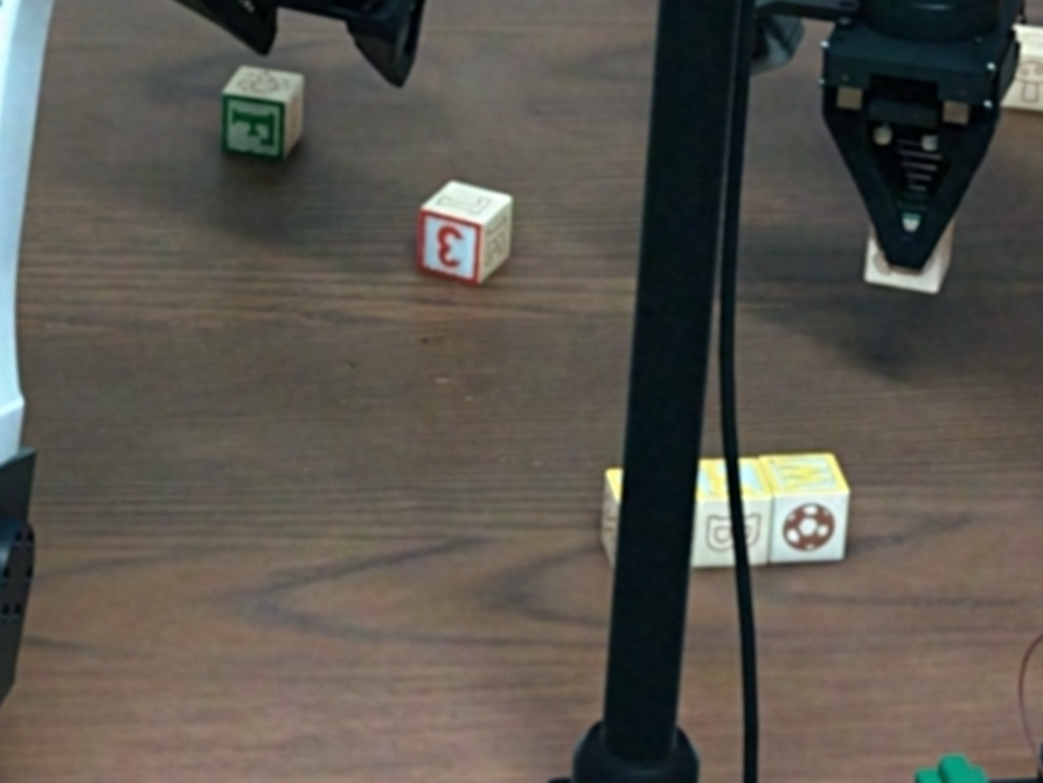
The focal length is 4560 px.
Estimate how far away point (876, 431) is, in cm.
184.0
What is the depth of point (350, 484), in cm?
178.1
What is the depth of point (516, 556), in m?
1.74
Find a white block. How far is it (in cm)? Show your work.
Location: (460, 220)
Opposite edges: (452, 278), (475, 188)
Size in pixels = sqrt((475 - 452)**2 + (278 - 188)**2) = 93 px
True size ~ 4.1 cm
Depth = focal length * true size / size in pixels = 4560 * 4.1 / 93 = 201.0 cm
